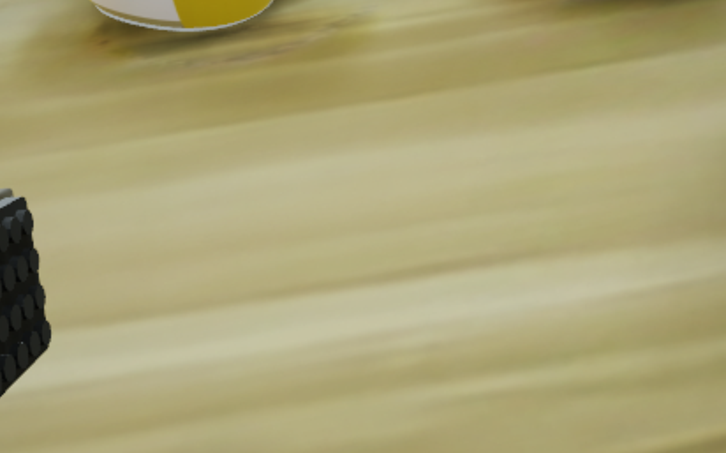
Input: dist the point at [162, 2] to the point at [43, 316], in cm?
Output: 17.1 cm
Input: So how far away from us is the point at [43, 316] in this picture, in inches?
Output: 4.8 in
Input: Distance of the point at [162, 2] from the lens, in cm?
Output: 27.5 cm
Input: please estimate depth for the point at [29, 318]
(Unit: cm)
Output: 11.5 cm
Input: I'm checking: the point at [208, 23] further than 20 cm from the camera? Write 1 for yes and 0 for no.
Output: 1
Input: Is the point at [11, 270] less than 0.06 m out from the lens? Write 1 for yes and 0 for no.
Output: 0
